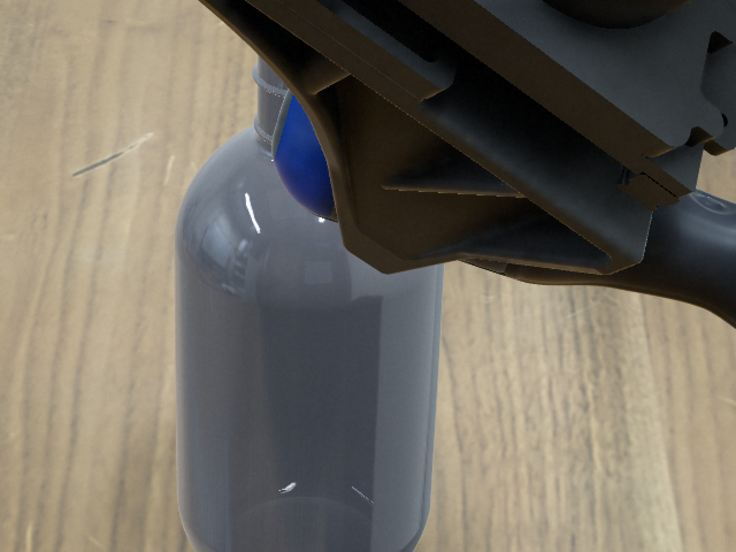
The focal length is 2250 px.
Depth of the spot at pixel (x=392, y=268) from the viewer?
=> Depth: 44.7 centimetres.
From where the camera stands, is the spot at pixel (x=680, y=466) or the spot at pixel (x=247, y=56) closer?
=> The spot at pixel (x=680, y=466) is the nearer one.
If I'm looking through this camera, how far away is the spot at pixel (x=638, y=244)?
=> 38.5 centimetres from the camera.
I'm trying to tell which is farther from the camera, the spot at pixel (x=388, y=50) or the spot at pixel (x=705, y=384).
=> That would be the spot at pixel (x=705, y=384).
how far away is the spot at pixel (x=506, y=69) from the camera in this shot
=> It's 35.3 centimetres away.
